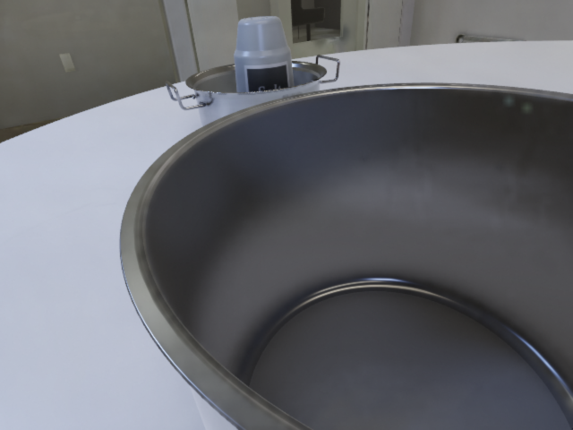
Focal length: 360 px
What's the extra depth of the spot at pixel [390, 30] beyond the spot at pixel [569, 7] in mm?
=> 462 millimetres
What depth would a depth sensor at the camera report for the spot at pixel [517, 15] in mm?
=> 1230 millimetres
What's the camera depth reading for the spot at pixel [328, 290] in mm?
=> 125 millimetres
Estimate the camera's range to the spot at pixel [469, 55]. Report lengths in mm.
=> 458 millimetres
Along the viewing direction, how far away is the spot at pixel [196, 317] in mm?
=> 71 millimetres
